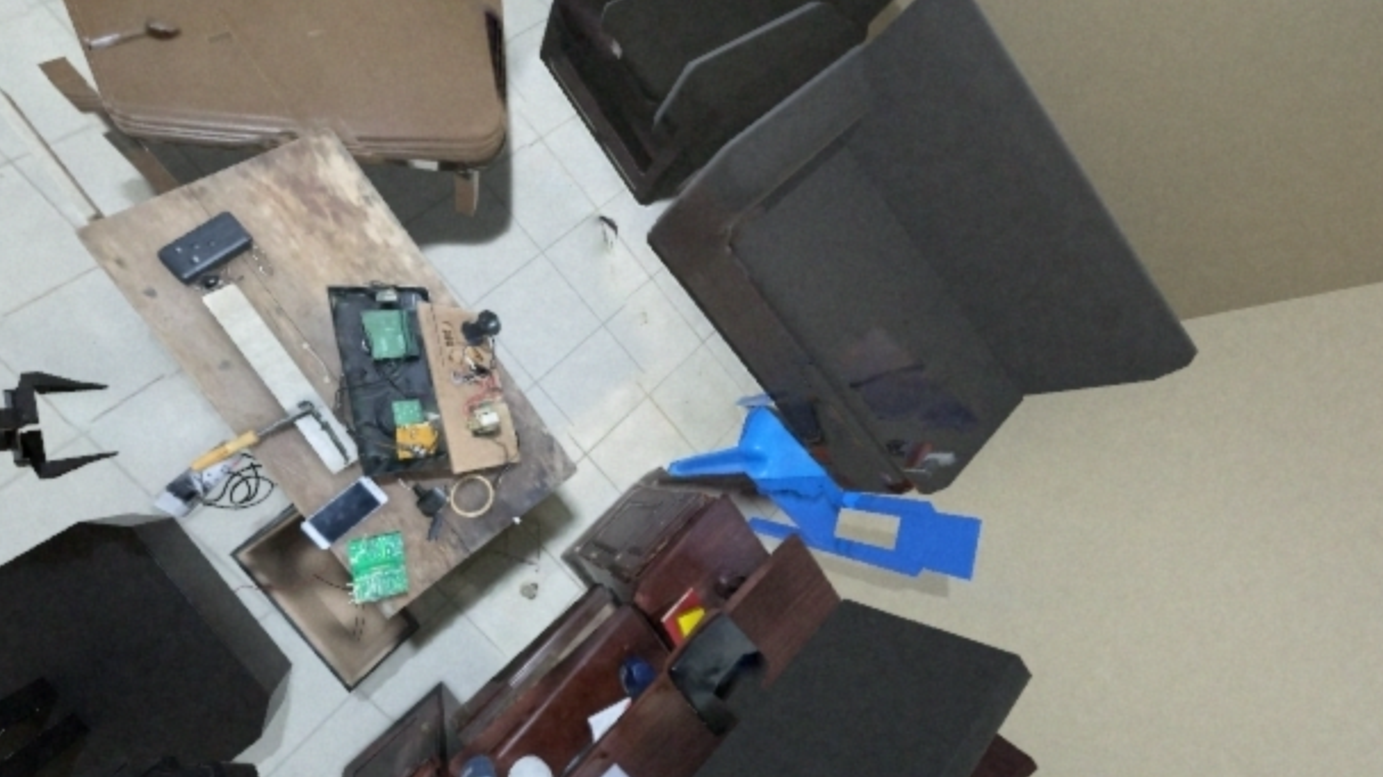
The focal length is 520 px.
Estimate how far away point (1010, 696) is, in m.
0.679
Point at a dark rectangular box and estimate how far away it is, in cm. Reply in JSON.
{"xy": [197, 251], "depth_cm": 97.8}
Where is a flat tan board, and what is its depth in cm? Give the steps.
Position in the image: (463, 331)
Edge pixels: (457, 307), (486, 467)
Apparent size = sqrt((486 - 457)^2 + (467 - 307)^2) = 163 px
Physical size ≈ 35.1 cm
Distance = focal length * physical size / apparent size = 520 * 35.1 / 163 = 112.0 cm
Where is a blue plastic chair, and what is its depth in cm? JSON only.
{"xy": [780, 459], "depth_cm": 153.3}
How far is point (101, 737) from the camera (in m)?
1.079
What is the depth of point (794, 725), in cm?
81.0
